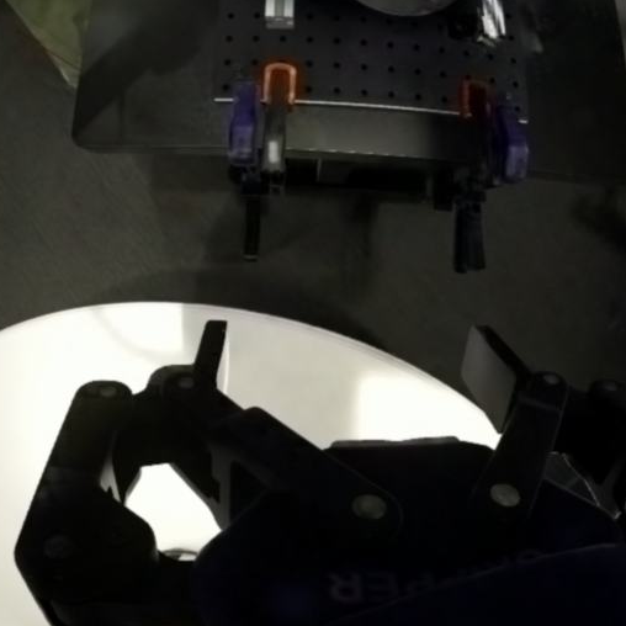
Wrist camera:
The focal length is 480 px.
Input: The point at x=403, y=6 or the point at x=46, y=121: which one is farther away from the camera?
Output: Of the point at x=403, y=6 and the point at x=46, y=121, the one farther from the camera is the point at x=46, y=121.
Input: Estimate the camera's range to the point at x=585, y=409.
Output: Seen from the camera, the point at x=585, y=409 lies at a depth of 119mm.
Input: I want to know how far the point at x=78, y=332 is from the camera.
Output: Judging by eye, the point at x=78, y=332 is 391mm from the camera.
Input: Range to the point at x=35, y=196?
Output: Judging by eye, the point at x=35, y=196 is 1407mm from the camera.
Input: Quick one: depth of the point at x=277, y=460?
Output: The distance between the lens and the point at x=277, y=460 is 85mm.
